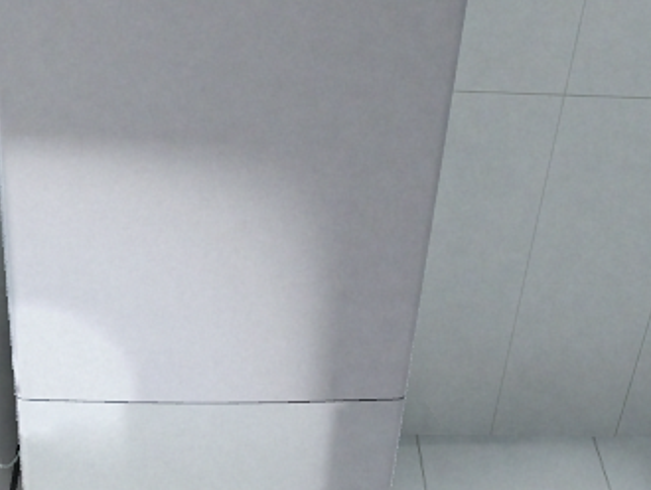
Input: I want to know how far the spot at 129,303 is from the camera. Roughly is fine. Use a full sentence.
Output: The range from the camera to the spot at 129,303 is 2.1m.
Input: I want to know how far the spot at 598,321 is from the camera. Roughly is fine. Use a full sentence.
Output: The range from the camera to the spot at 598,321 is 3.3m.
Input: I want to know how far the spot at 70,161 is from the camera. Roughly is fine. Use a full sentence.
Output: The range from the camera to the spot at 70,161 is 2.0m.
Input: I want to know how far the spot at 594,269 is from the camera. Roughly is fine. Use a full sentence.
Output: The range from the camera to the spot at 594,269 is 3.2m.
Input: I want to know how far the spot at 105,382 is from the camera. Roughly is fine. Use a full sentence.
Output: The range from the camera to the spot at 105,382 is 2.2m.
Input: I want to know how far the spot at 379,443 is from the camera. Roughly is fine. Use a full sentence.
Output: The range from the camera to the spot at 379,443 is 2.4m.
